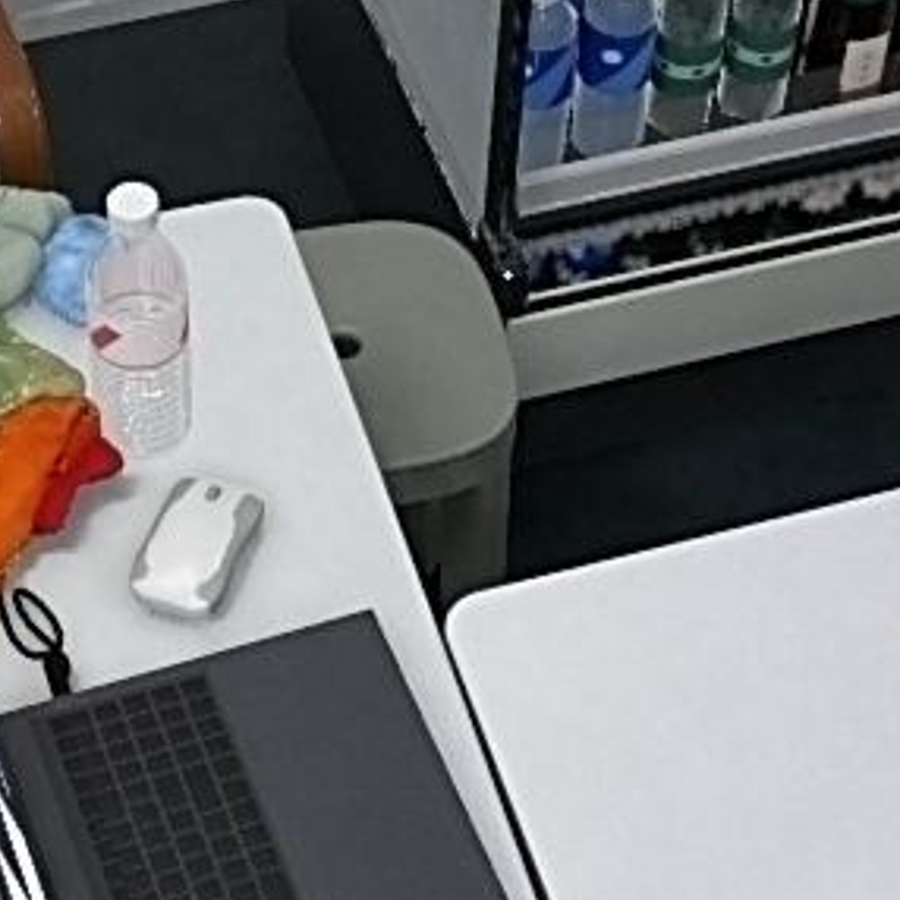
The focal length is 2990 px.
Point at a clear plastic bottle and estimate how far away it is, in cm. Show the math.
Pixel: (130, 265)
Endpoints: (88, 323), (188, 318)
Size in the image = √((188 − 88)² + (323 − 318)²) = 100 px
True size ≈ 6.3 cm
Distance = focal length × true size ÷ size in the image = 2990 × 6.3 ÷ 100 = 188.4 cm
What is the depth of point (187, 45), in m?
3.30
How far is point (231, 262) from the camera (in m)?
2.07
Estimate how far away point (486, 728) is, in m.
1.80
